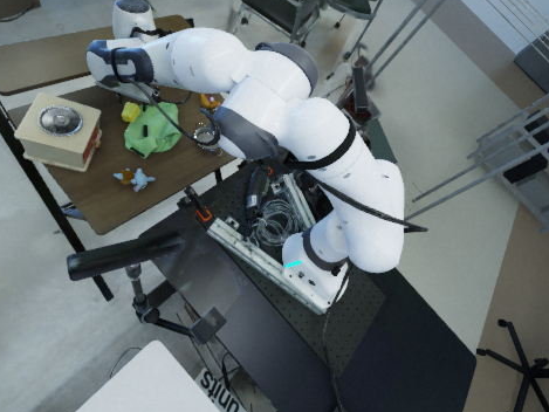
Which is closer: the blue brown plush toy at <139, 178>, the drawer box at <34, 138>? The drawer box
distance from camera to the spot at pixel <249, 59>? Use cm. 50.5 centimeters
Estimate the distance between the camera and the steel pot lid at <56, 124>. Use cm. 83.3 centimeters
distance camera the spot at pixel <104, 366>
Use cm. 135.5 centimeters
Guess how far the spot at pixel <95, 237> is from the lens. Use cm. 152.2 centimeters
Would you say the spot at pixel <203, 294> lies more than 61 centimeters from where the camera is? Yes
